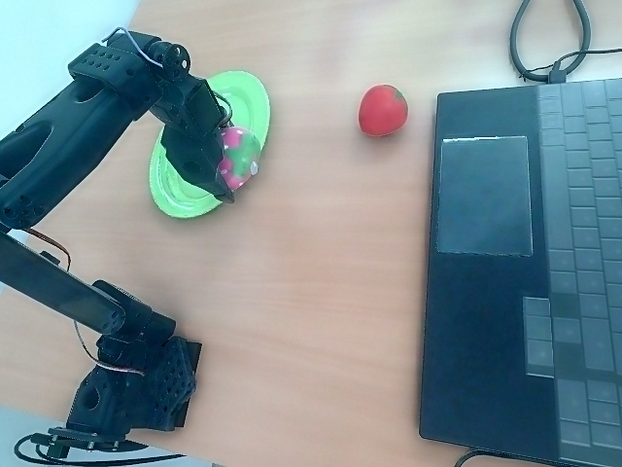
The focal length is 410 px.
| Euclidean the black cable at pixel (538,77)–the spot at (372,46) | 20.1 cm. |
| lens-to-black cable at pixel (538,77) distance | 42.5 cm. |
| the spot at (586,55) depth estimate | 42.7 cm. |
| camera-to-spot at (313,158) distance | 47.7 cm. |
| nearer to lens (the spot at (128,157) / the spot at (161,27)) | The spot at (128,157). |
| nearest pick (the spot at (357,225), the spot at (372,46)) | The spot at (357,225). |
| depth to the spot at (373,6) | 55.4 cm. |
